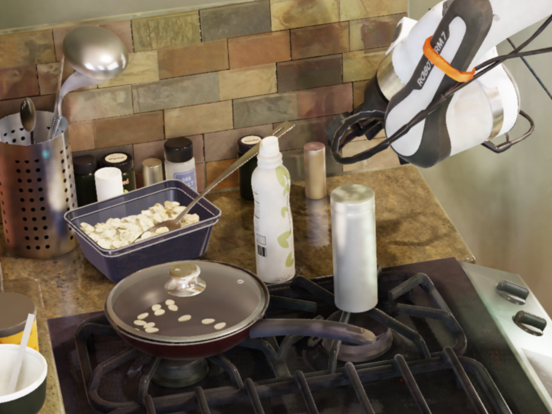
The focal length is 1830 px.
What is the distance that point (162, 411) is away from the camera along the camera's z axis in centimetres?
215.7

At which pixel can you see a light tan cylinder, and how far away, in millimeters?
[314, 167], 2648 millimeters

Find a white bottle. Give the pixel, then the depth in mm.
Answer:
(278, 253), 2439 mm

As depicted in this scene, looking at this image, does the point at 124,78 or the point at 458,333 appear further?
the point at 124,78

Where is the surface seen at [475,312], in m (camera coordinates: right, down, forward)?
(0.257, 0.136, 2.356)

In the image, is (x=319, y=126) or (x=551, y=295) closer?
(x=319, y=126)

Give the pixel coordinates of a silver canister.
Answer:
(362, 281)

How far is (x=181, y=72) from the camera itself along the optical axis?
260.7 centimetres

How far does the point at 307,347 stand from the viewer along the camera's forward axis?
91.74 inches

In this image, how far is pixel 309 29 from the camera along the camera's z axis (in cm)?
262.1

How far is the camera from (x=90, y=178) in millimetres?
2619

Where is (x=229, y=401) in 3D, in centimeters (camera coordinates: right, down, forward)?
(-5.5, 23.0, 217.0)

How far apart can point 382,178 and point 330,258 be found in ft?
0.812

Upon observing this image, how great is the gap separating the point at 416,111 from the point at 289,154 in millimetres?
512

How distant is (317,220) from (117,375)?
0.455 meters

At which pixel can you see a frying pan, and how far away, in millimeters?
[201,350], 2163 millimeters

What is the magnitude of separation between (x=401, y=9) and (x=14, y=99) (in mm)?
569

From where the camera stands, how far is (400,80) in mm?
2355

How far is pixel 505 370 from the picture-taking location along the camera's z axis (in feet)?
7.331

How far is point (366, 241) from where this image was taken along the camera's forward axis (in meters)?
2.228

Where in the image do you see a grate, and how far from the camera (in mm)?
(87, 334), 2287 mm

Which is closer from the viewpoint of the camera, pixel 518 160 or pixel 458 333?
pixel 458 333

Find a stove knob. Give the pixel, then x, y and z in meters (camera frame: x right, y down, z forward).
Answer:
[525,322], at (0.322, 0.148, 2.358)
